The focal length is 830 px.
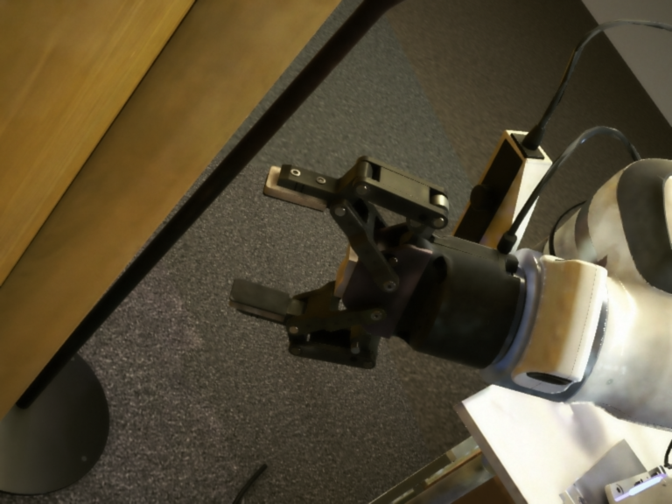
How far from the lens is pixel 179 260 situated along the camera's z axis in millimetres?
2043

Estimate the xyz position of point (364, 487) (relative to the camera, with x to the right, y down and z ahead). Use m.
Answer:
(0.067, 0.559, 1.966)

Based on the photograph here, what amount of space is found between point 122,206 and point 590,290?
0.54 meters

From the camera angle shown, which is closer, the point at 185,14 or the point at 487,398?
the point at 185,14

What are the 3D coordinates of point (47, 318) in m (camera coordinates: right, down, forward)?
(-0.334, 0.078, 0.962)

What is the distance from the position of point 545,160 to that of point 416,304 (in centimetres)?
12.6

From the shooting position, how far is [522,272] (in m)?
0.51

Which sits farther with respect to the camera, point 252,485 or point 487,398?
point 252,485

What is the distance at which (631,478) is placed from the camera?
1.25 metres

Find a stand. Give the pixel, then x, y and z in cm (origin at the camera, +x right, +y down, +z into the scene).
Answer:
[57, 402], at (-53.1, 28.6, 157.9)

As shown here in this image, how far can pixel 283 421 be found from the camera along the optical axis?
1932 millimetres

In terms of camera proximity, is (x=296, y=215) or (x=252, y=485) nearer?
(x=252, y=485)

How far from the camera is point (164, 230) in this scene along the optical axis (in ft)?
4.03

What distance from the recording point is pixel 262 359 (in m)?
2.01

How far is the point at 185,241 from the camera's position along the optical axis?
2096mm

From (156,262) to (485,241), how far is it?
0.80 m

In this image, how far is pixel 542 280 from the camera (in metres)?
0.48

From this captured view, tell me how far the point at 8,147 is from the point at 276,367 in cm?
165.1
